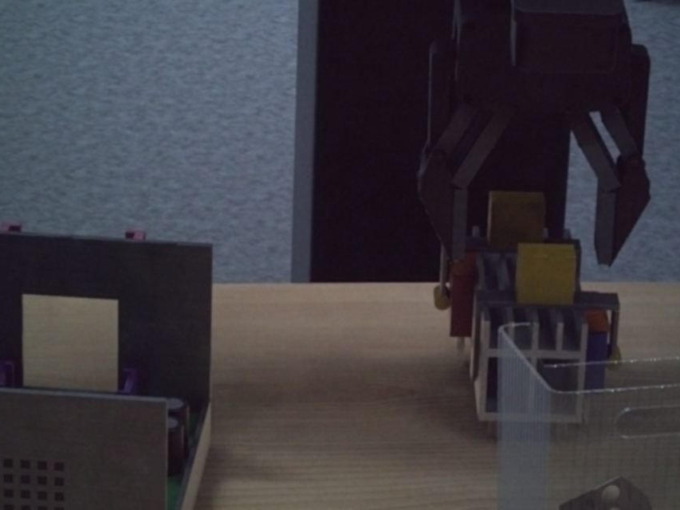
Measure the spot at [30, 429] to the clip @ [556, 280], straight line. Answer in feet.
Approx. 0.9 ft.

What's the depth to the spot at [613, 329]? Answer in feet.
Approx. 4.6 ft.

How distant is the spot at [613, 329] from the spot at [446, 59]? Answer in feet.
Approx. 0.5 ft.

